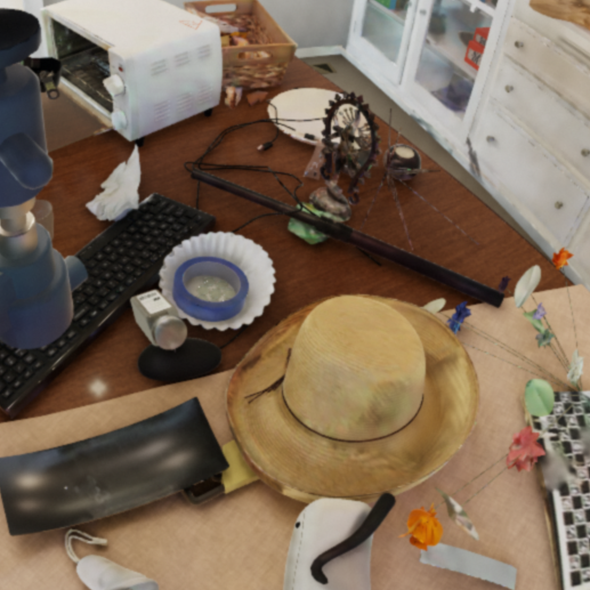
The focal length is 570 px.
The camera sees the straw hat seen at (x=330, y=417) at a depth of 0.613 m.
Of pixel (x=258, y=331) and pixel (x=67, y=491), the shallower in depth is pixel (x=67, y=491).
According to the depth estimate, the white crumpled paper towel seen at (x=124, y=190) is 0.918 m from the camera.
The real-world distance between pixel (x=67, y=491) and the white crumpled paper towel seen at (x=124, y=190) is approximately 0.523 m.
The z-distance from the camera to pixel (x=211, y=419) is 0.702 m.
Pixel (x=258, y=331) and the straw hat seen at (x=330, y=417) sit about 0.228 m from each other.
